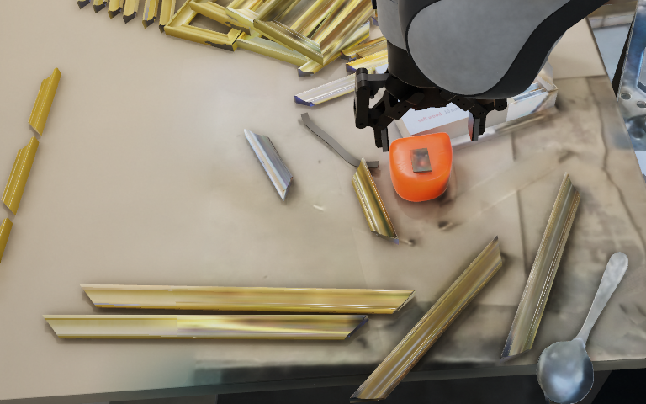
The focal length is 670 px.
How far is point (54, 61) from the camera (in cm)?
95.5
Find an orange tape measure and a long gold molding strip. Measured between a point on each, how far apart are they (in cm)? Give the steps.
Orange tape measure: at (414, 155), depth ~ 73.2 cm
Long gold molding strip: at (263, 295), depth ~ 68.9 cm
Difference across the image ~ 21.7 cm
Depth difference = 73.2 - 68.9 = 4.3 cm
Distance = sqrt(difference across the image**2 + depth difference**2) = sqrt(21.7**2 + 4.3**2) = 22.1 cm
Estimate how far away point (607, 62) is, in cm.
213.1
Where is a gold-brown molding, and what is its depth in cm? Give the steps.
Position in the image: (406, 358)
Edges: (422, 317), (441, 334)
Size in pixels = sqrt((441 - 422)**2 + (334 - 317)**2) = 25 px
Real size ~ 2.4 cm
Depth = focal length * real size / size in pixels = 670 * 2.4 / 25 = 64.3 cm
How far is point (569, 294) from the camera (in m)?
0.66
